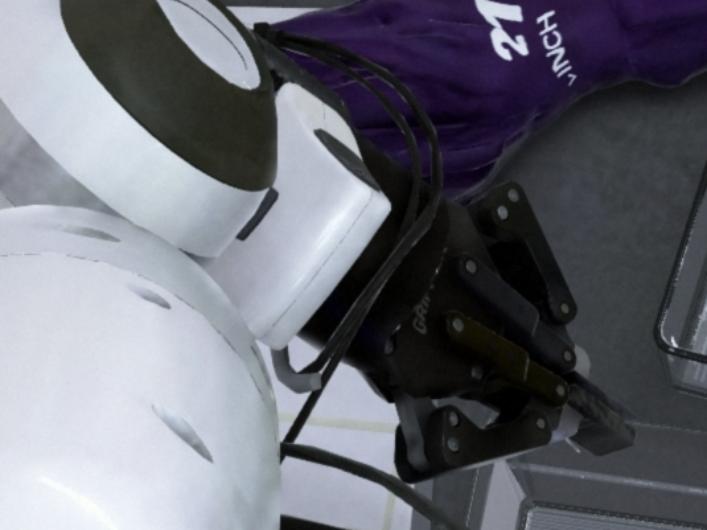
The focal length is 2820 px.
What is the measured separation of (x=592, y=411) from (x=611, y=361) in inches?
6.96

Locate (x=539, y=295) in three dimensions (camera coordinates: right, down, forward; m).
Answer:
(0.072, 0.012, 1.088)

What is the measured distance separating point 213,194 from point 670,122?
48.5cm

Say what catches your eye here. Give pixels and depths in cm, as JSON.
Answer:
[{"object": "purple umbrella", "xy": [665, 28], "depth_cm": 126.4}]

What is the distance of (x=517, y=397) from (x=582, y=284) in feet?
0.674

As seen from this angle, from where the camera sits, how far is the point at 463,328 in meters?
1.031

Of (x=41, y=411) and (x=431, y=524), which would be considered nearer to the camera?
(x=41, y=411)

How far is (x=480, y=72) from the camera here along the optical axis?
4.091 feet

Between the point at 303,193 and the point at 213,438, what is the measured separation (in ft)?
1.170

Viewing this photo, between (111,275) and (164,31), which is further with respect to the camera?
(164,31)

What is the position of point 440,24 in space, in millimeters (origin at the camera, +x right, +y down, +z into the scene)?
(39, -106, 1248)

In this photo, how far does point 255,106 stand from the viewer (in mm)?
866

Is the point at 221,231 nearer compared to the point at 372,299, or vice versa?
the point at 221,231

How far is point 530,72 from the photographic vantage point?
4.124ft

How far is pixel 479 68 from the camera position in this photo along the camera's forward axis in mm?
1247

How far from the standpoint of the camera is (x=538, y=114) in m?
1.273

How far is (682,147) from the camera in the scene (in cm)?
129.0

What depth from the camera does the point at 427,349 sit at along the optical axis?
1.026m
